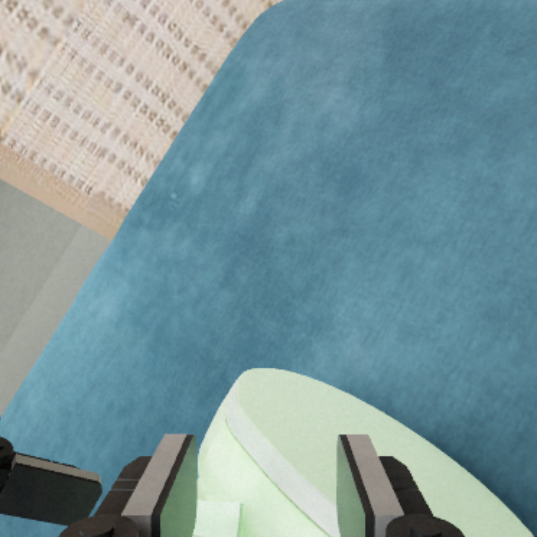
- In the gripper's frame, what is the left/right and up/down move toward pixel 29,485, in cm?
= left: 9.4, then down: 4.7
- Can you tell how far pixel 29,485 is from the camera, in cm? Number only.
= 22.0
